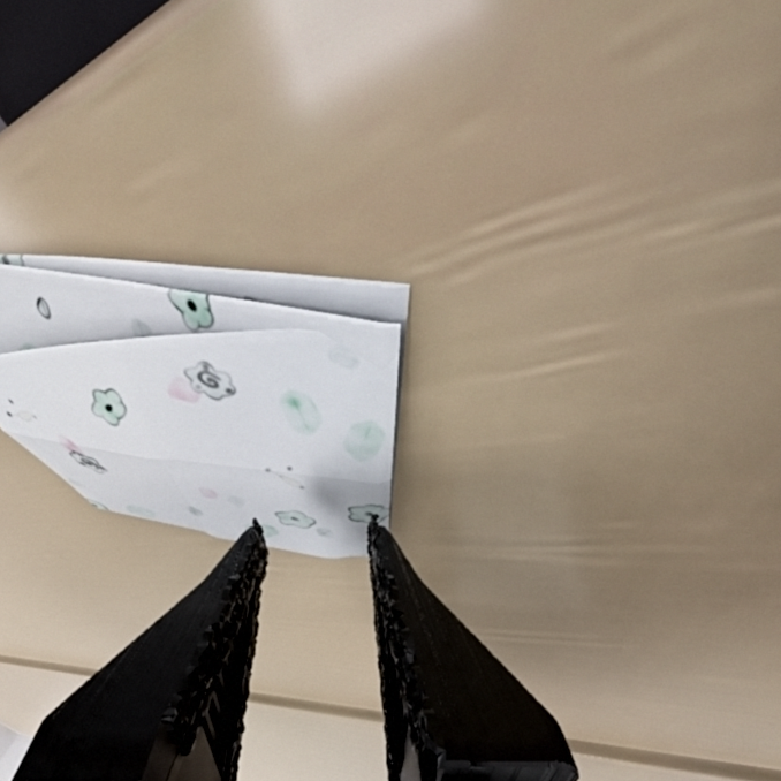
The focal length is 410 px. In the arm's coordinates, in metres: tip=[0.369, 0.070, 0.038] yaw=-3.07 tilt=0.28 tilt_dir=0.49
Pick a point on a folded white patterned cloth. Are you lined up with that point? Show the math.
Folded white patterned cloth: at (278, 412)
Going straight down, the gripper lands at: (338, 476)
Error right in the picture ≈ -0.023 m
Error up in the picture ≈ 0.027 m
Picture right, in the arm's axes = (cos(yaw), sin(yaw)) = (cos(-3.07), sin(-3.07)) = (-0.997, -0.072)
Picture up, in the arm's axes = (-sin(yaw), cos(yaw)) = (0.072, -0.997)
Move = error right · picture right + error up · picture up = -0.023 · (-0.997, -0.072) + 0.027 · (0.072, -0.997) = (0.025, -0.025) m
New position = tip + move = (0.369, 0.070) + (0.025, -0.025) = (0.394, 0.045) m
Length of the move = √(0.025² + (-0.025)²) = 0.035 m
Lined up (within 0.02 m)? 0.035 ≥ 0.02, so no
